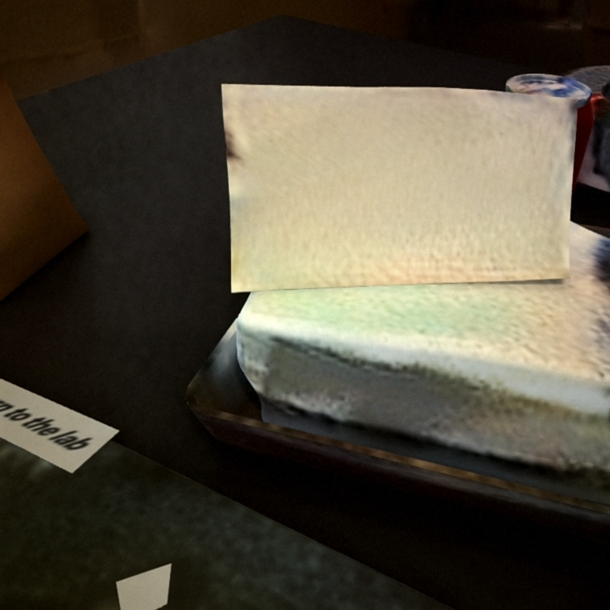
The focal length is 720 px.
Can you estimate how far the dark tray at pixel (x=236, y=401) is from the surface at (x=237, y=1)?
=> About 158.4 centimeters.
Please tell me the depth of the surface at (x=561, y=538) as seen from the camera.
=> Looks like 31.1 centimeters.
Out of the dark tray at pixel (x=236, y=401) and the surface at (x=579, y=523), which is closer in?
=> That's the surface at (x=579, y=523).
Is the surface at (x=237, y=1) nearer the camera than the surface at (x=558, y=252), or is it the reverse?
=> It looks like the surface at (x=558, y=252) is nearer.
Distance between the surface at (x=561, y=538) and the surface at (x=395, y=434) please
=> 8.3 centimeters
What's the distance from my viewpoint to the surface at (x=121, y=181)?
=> 57.5 centimeters.
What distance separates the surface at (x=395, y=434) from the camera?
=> The depth is 32.8 centimeters.
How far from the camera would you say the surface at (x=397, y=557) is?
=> 30.2 centimeters, roughly.
